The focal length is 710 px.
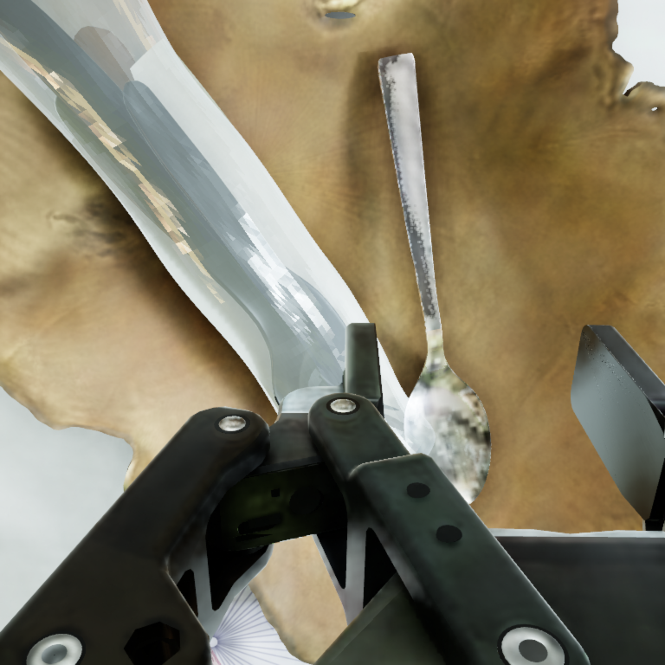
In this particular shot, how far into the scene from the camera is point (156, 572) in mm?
86

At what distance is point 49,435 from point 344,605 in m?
0.20

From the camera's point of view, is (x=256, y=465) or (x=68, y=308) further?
(x=68, y=308)

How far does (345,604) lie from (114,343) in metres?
0.14

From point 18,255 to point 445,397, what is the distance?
16.0cm

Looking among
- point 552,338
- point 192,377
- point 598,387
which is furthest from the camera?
point 552,338

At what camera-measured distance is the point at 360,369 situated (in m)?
0.14

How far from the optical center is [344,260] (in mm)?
259

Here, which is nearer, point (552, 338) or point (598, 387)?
point (598, 387)

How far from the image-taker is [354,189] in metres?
0.25

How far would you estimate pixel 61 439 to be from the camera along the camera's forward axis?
0.28m

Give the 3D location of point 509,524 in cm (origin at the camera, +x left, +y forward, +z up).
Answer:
(-7.0, 28.1, -7.6)

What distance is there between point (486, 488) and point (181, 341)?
5.22 inches

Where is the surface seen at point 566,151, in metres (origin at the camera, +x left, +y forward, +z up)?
(-0.076, 0.230, 0.058)

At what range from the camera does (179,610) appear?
8.0 cm

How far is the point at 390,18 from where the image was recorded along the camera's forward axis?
226mm

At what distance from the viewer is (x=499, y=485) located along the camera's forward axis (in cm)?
28.0
